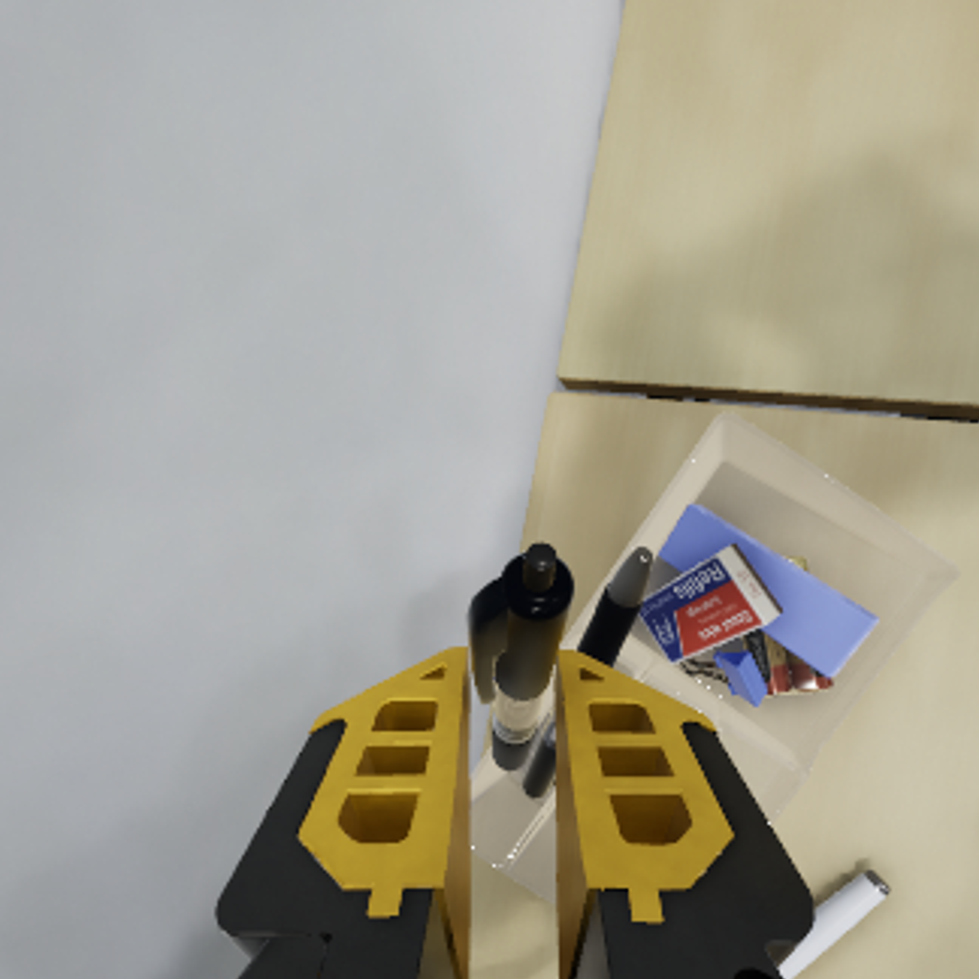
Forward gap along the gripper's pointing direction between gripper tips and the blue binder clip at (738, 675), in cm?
The gripper's remaining advance to be level with the blue binder clip at (738, 675) is 4.8 cm.
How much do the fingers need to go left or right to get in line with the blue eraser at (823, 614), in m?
To be in line with the blue eraser at (823, 614), the fingertips should slide 0.104 m right.
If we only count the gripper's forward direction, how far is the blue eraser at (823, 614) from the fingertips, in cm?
For the fingertips to be even with the blue eraser at (823, 614), the arm must advance 5.2 cm.
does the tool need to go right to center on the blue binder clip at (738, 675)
yes
